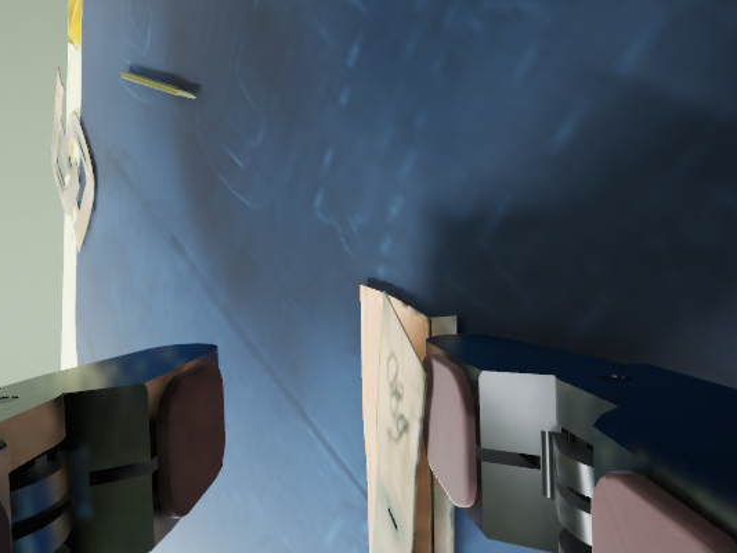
Determine whether the thin yellow rod at x=151, y=83 or the surface at x=541, y=68 is closer to the camera.
=> the surface at x=541, y=68
Can you estimate how far the pale interlocked cutout at x=78, y=226 is from the thin yellow rod at x=151, y=83?
=> roughly 21.5 centimeters
For the log: distance between the surface at x=541, y=68 and the surface at x=409, y=414?
=> roughly 9.3 centimeters
How much distance separates the camera from the pale interlocked cutout at x=78, y=226?
=> roughly 39.9 centimeters
From where the camera is, is the surface at x=393, y=340 the more distant one compared to the surface at x=309, y=317? (Y/N)
=> N
